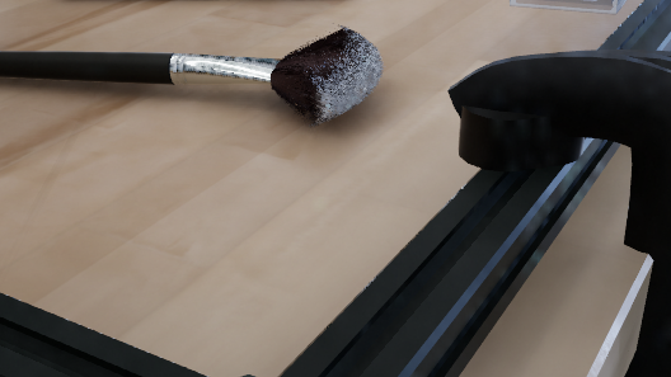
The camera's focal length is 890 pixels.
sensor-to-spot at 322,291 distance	21.2 cm.
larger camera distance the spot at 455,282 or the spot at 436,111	The spot at 436,111.
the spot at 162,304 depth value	20.8 cm.
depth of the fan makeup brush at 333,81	29.0 cm.
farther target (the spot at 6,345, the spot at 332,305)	The spot at 332,305.
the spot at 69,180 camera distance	26.4 cm.
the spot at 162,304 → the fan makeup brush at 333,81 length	11.1 cm.
